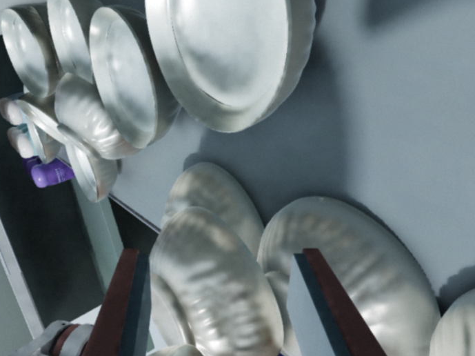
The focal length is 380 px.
How far ahead of the fingertips is the steel bowl at (211,297), measured along the gripper's pointing direction? ~84 millimetres
For this frame, decide whether the end effector is aligned with the steel bowl at (211,297) to within 36 millimetres. (Y/N) N
What's the approach distance from the fingertips to the spot at pixel (441,259)? ~63 millimetres
